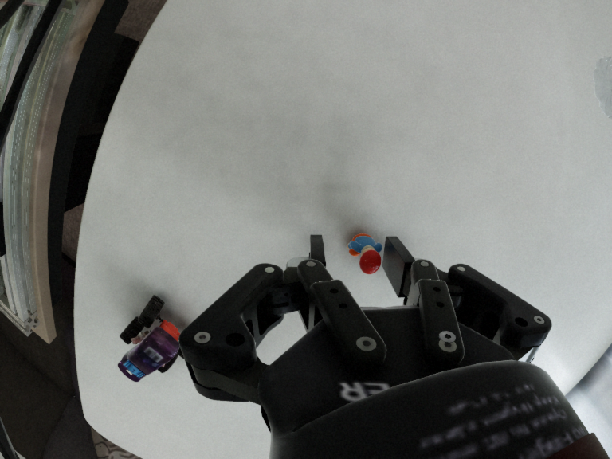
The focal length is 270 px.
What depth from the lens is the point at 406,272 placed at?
0.131 meters

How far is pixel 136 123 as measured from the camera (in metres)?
0.154

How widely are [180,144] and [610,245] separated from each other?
1.497ft

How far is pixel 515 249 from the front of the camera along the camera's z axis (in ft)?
0.603

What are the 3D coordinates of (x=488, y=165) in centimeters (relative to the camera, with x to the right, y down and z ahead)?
(12.9, -4.5, 16.1)

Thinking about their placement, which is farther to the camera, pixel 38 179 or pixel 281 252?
pixel 38 179

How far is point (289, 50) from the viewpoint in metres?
0.140

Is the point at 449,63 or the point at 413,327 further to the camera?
the point at 449,63

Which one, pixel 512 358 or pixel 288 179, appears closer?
pixel 512 358

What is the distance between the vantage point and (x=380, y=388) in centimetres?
6.1

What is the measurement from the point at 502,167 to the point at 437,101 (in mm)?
71

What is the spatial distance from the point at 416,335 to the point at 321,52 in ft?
0.508

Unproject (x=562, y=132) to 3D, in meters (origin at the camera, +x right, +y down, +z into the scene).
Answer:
(0.213, -0.080, 0.147)

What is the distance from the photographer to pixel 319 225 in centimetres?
17.9

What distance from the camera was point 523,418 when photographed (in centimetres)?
2.4

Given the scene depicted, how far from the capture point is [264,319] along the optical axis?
11.9 cm

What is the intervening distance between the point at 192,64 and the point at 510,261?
283 mm

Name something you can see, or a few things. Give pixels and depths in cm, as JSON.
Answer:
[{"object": "purple toy car", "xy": [155, 349], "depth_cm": 16.8}]
